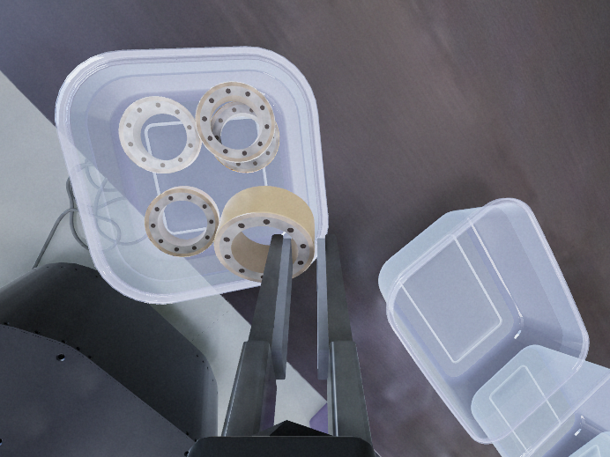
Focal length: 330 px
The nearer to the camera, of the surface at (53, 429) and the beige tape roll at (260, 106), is the beige tape roll at (260, 106).
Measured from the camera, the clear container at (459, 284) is 27.4 centimeters away.
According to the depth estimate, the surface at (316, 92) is 21.7 centimeters from the camera.
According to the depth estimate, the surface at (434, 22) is 22.6 centimeters from the camera.
